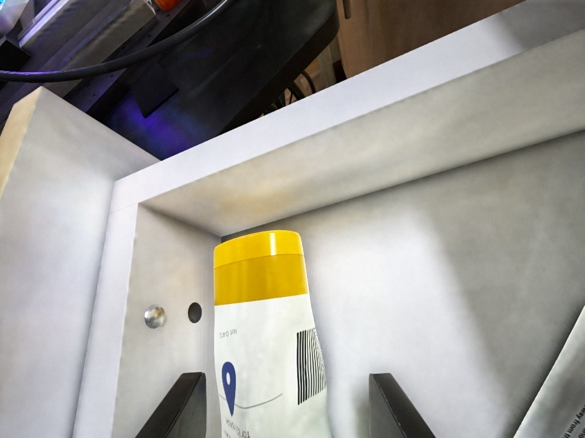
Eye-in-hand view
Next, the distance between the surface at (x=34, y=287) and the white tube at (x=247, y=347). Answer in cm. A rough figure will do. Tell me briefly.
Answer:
Looks like 7cm.
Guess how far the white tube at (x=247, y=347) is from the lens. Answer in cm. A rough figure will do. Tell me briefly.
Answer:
About 8cm.
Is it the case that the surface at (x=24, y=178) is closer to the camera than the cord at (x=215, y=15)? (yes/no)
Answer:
yes
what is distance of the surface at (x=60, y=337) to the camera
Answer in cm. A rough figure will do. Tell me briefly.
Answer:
Estimated at 7cm.
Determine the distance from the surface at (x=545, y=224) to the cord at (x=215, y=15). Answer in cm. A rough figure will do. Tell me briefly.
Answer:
Estimated: 21cm.
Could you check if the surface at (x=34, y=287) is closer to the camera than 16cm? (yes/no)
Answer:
yes
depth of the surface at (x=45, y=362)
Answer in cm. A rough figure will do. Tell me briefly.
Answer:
About 7cm.
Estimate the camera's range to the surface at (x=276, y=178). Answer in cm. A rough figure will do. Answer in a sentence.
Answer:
That's 9cm.
